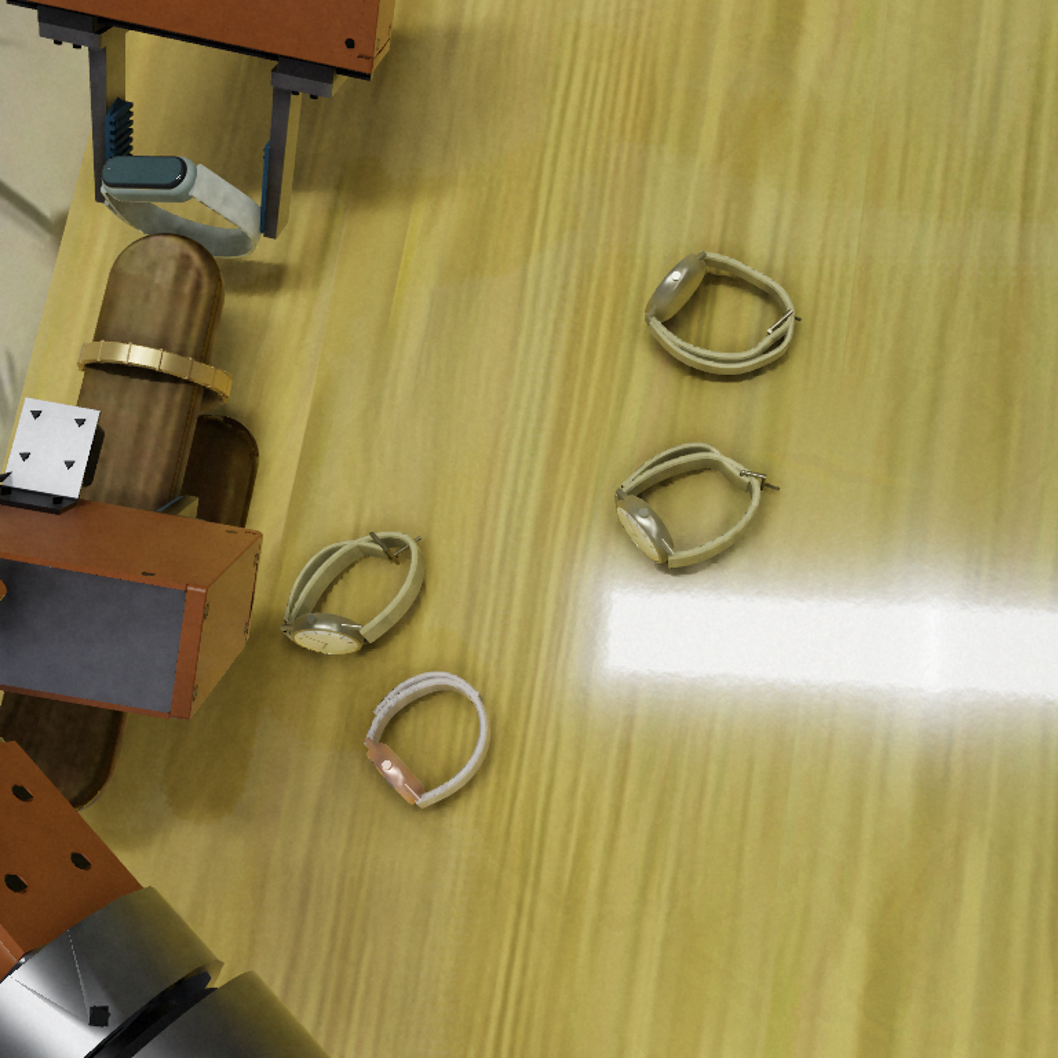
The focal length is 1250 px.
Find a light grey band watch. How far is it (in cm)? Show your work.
Position in the image: (152, 177)
Edges: (101, 175), (260, 227)
Span in pixels = sqrt((260 - 101)^2 + (227 - 175)^2) = 167 px
True span ≈ 7.0 cm
Distance = focal length * true span / span in pixels = 1250 * 7.0 / 167 = 52.4 cm
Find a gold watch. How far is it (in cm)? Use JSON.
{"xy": [131, 356], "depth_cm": 53.2}
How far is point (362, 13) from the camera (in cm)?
50.3
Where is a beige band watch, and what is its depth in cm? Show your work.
Position in the image: (683, 273)
Edges: (658, 285), (786, 349)
Span in pixels = sqrt((786 - 658)^2 + (349 - 285)^2) = 143 px
True span ≈ 6.1 cm
Distance = focal length * true span / span in pixels = 1250 * 6.1 / 143 = 53.3 cm
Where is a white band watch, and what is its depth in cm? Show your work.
Position in the image: (389, 769)
Edges: (386, 779), (475, 690)
Span in pixels = sqrt((475 - 386)^2 + (779 - 690)^2) = 126 px
True span ≈ 5.3 cm
Distance = focal length * true span / span in pixels = 1250 * 5.3 / 126 = 52.6 cm
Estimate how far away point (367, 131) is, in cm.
62.9
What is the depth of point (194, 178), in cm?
53.6
